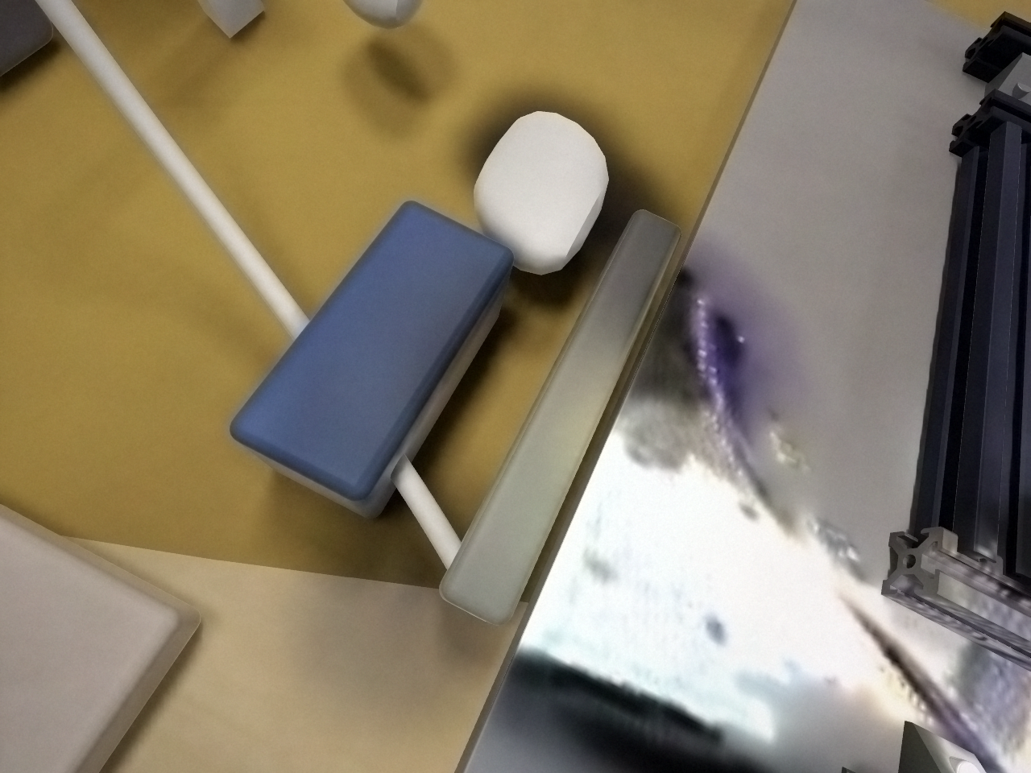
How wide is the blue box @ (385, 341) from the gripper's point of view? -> 49 mm.
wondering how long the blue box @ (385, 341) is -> 88 mm.
